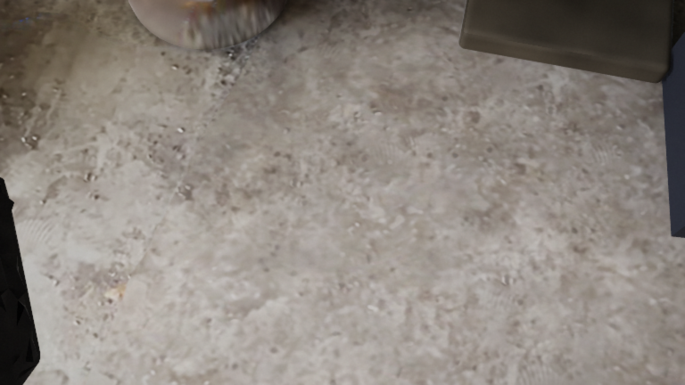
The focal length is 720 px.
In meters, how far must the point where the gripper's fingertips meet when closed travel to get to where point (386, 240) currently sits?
0.978

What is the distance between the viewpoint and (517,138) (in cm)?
112.9

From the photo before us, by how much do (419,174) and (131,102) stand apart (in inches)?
18.52

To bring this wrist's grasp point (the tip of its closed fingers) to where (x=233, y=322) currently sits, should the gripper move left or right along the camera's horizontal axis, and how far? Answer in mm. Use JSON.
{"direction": "left", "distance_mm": 158}

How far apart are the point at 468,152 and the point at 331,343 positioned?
1.186 ft

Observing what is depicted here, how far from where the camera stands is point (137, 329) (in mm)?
1015

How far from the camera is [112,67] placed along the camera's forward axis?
117.8 cm

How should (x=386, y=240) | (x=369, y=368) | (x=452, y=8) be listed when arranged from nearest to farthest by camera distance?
(x=369, y=368), (x=386, y=240), (x=452, y=8)

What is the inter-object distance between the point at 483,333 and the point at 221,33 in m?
0.612

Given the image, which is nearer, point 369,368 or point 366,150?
point 369,368

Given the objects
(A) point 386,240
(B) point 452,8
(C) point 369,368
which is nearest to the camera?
(C) point 369,368

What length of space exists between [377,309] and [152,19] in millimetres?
574

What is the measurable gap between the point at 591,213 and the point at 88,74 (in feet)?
2.686

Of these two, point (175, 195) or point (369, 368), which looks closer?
point (369, 368)

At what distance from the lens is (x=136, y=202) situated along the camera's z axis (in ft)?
3.568

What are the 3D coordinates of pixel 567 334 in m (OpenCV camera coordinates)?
(0.315, 0.199, 1.013)

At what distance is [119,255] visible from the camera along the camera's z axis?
1056 millimetres

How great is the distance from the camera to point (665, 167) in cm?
111.1

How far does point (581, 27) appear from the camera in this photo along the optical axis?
3.769ft

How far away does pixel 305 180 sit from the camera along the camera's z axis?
1.102 meters

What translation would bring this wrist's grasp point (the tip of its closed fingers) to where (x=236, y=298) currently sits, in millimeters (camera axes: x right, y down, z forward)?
(-155, 143, 941)

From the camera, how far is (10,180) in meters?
1.101

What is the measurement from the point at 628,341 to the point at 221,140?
2.179ft

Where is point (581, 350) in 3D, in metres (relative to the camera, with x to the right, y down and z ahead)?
(0.331, 0.219, 1.004)

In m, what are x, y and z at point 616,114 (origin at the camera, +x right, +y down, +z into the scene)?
(0.434, -0.123, 1.146)

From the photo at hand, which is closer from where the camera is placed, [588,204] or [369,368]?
[369,368]

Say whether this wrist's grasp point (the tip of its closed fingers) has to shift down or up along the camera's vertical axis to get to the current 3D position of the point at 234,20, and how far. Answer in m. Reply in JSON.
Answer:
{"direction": "up", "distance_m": 0.277}
